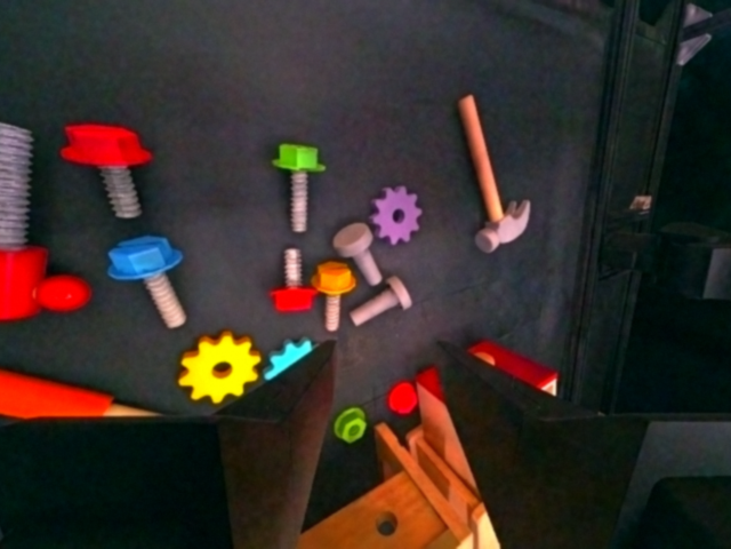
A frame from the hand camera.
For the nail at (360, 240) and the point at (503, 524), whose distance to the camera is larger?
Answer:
nail at (360, 240)
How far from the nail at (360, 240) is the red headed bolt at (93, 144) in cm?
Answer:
15.4
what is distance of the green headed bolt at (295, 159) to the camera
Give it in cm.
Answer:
18.2
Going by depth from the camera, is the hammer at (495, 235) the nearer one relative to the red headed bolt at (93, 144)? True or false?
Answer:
false
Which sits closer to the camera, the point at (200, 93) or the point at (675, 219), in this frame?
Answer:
point at (200, 93)
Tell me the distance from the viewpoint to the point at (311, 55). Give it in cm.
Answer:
20.2
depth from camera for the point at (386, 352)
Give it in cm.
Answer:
29.0
